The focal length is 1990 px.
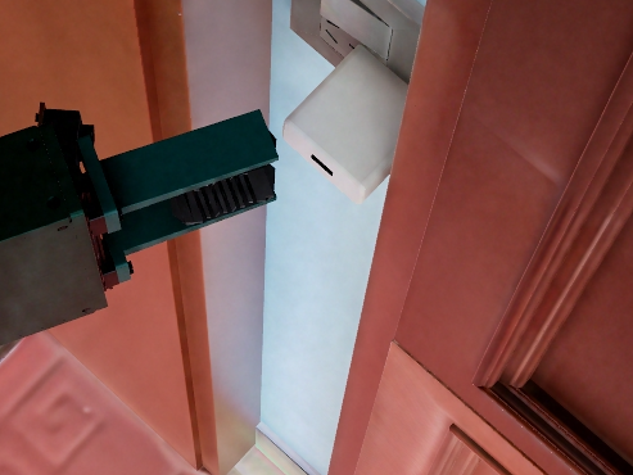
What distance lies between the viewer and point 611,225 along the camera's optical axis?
0.666m

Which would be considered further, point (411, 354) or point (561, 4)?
point (411, 354)

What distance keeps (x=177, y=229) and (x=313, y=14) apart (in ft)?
0.388

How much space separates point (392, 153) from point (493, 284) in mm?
119

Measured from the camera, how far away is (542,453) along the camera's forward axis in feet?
3.100

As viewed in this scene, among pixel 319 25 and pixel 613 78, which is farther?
pixel 319 25

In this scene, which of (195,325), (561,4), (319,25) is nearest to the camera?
(561,4)

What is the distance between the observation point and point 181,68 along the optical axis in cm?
94.9

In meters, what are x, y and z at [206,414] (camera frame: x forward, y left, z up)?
(1.762, 0.098, -0.157)

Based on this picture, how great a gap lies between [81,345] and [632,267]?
1.326m

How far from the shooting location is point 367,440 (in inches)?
48.03

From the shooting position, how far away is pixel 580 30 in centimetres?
55.6

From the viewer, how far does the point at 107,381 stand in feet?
6.726

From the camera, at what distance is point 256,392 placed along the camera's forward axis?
1.826 m

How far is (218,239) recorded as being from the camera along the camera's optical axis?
4.120 ft

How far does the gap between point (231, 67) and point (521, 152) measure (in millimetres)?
364

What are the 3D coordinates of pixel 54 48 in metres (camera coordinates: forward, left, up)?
(1.077, 0.142, 0.103)

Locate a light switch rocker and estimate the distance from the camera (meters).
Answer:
[343, 17], 0.890 meters

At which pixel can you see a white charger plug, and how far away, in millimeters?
(367, 105), 898 millimeters
